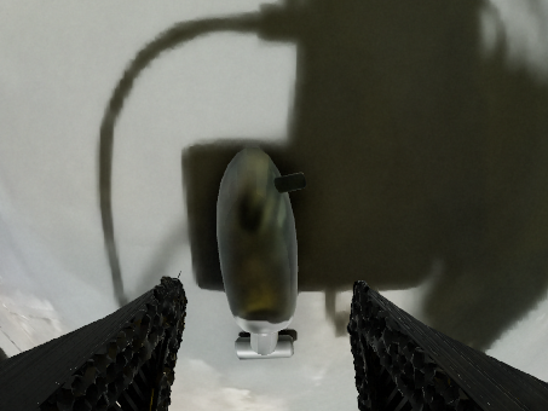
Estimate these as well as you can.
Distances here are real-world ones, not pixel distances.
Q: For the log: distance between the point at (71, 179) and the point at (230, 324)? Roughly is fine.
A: 11 cm.
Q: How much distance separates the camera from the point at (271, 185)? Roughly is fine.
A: 10 cm.
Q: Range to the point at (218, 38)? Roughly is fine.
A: 9 cm.
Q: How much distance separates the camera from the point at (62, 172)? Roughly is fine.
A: 11 cm.
